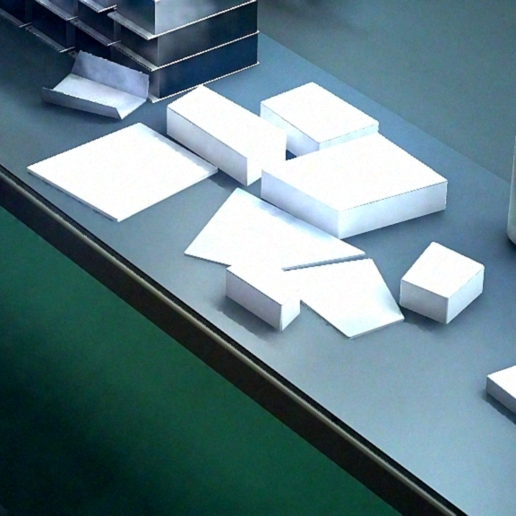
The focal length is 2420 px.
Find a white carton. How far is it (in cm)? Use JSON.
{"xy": [377, 193], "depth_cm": 176.8}
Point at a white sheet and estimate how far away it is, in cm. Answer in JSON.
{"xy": [240, 224], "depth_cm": 177.5}
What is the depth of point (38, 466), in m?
2.74
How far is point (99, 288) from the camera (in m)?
3.04
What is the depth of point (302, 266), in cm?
173.1
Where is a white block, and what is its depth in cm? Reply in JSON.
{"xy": [267, 286], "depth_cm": 167.1}
